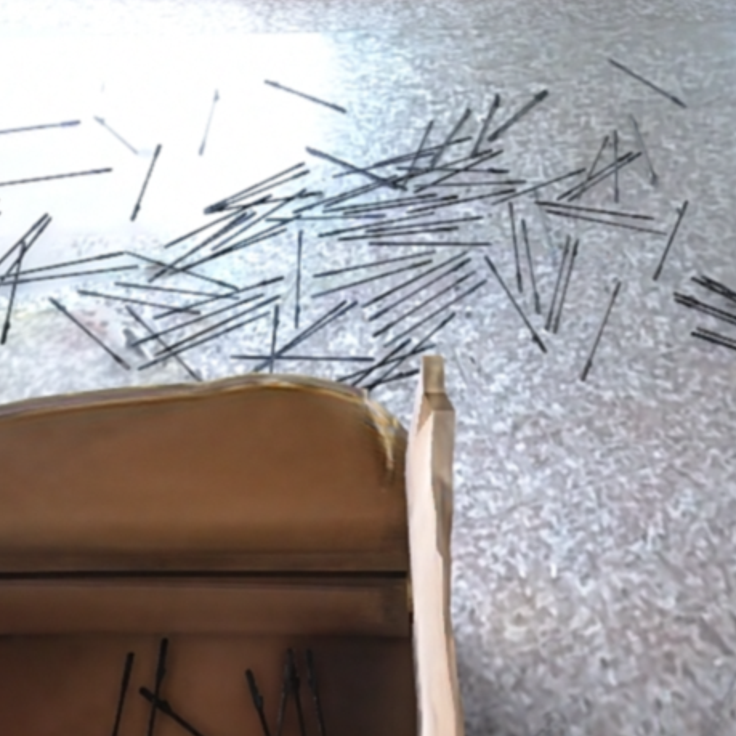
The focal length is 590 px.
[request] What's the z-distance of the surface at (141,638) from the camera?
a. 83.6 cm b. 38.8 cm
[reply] b
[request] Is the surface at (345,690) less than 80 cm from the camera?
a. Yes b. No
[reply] a
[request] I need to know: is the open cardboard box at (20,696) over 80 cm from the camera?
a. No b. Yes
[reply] a
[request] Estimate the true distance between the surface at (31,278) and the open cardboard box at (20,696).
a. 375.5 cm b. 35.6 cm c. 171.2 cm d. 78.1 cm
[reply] b
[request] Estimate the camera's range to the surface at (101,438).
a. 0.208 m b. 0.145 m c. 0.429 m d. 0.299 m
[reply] a
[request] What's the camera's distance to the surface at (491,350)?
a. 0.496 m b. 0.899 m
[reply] a
